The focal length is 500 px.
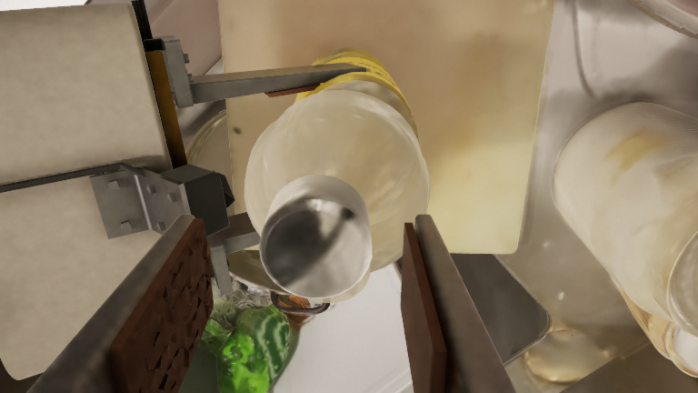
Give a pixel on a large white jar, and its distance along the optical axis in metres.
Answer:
(652, 196), 0.276 metres

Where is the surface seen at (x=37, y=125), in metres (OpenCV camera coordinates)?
(-0.115, -0.026, 0.185)

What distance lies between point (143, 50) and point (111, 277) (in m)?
0.10

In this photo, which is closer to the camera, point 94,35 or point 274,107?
point 94,35

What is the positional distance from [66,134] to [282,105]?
0.19m

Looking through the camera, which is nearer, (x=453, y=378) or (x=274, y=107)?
(x=453, y=378)

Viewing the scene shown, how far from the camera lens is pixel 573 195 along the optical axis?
13.96 inches

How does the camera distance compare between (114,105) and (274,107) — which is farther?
(274,107)

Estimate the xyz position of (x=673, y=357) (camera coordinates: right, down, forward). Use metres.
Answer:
(0.247, 0.122, 0.384)

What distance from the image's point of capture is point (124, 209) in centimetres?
20.4

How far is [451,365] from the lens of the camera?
0.08 metres

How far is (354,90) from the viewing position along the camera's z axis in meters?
0.23

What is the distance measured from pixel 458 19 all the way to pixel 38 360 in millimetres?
307

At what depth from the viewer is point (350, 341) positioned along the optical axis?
0.65 m

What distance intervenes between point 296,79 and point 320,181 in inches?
4.03

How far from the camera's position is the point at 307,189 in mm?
134

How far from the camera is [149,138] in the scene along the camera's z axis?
0.20 m

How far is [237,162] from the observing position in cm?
38.0
